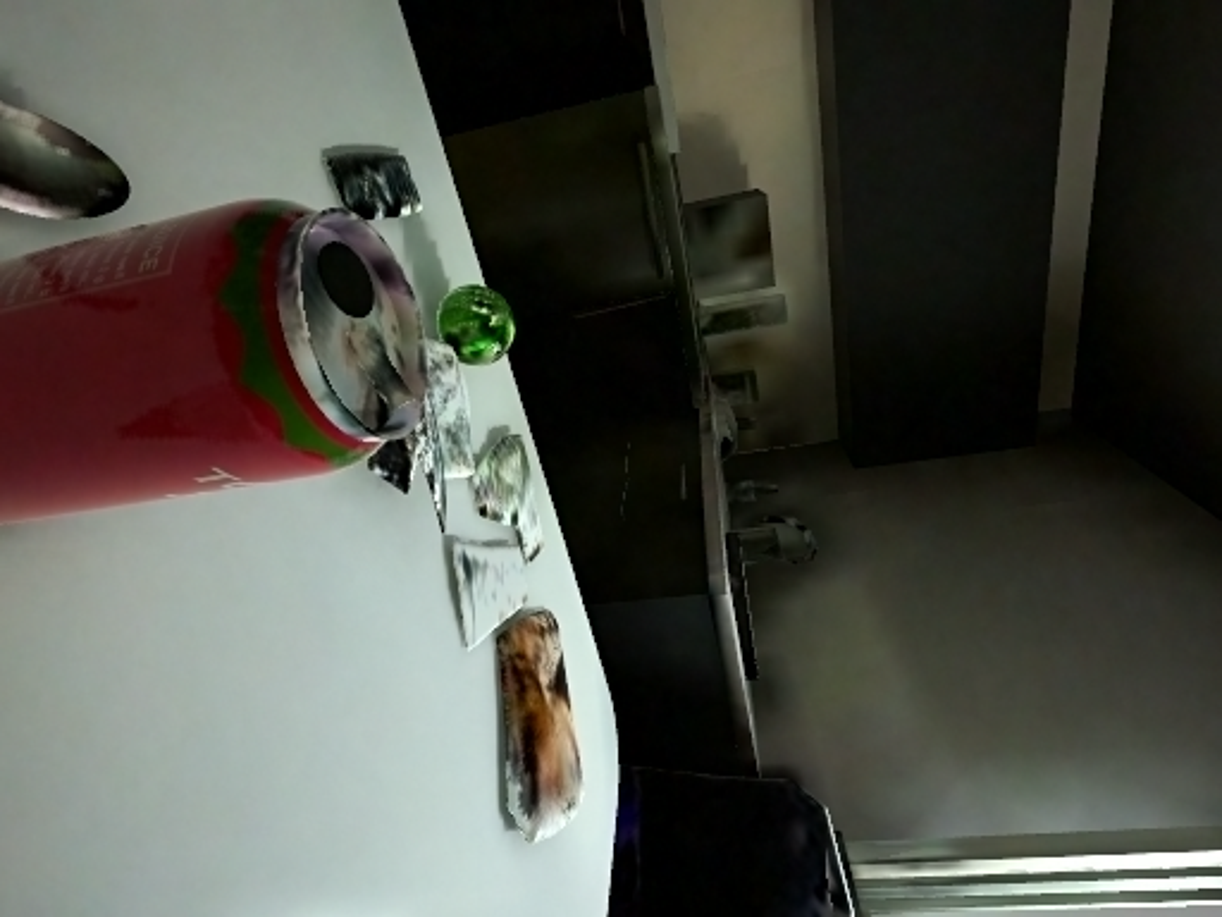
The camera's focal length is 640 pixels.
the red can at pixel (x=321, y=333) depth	14 cm
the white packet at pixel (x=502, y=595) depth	52 cm
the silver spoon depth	20 cm
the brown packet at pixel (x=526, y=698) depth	51 cm
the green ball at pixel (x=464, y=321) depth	47 cm
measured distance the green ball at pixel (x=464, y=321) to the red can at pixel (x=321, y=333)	34 cm
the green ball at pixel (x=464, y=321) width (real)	6 cm
